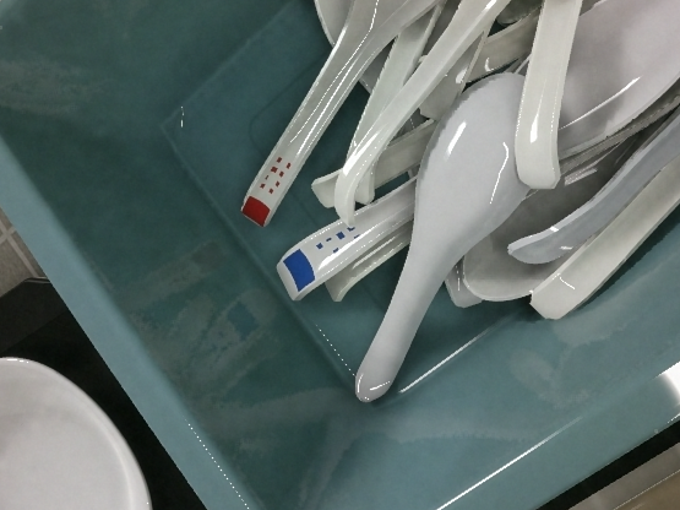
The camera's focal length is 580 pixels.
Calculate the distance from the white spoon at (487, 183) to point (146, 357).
It comes to 12.4 cm.
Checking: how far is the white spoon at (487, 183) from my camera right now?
19.6 cm.
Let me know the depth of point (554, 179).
Approximately 18.6 cm.
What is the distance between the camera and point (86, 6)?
Roughly 20.1 cm.
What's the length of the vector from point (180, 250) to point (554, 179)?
Around 13.7 cm.
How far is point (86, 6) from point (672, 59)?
Somewhere around 19.4 cm.
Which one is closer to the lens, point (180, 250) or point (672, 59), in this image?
The nearer one is point (672, 59).
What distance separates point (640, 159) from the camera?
About 19.4 cm from the camera.
